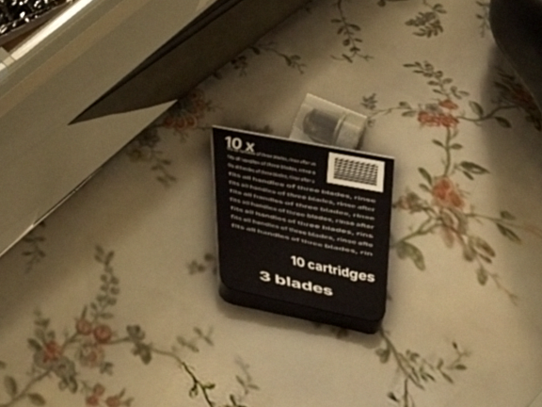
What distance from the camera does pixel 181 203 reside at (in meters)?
1.164

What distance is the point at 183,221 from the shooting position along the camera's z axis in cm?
115.9

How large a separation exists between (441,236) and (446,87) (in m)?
0.103

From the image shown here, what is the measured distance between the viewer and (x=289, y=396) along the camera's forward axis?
112.1cm

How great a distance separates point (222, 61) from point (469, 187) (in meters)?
0.166

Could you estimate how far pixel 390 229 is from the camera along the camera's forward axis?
3.775 ft

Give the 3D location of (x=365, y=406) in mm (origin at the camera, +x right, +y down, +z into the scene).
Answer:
(53, 113, 1122)

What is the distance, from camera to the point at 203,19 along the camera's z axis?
110.6 cm

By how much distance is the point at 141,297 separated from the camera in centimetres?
113.8

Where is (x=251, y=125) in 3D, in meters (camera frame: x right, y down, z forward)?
(-0.012, -0.047, 1.199)

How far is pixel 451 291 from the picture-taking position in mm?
1155

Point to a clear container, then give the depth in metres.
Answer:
(19, 159), 1.041 metres

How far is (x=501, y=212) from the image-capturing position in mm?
1177
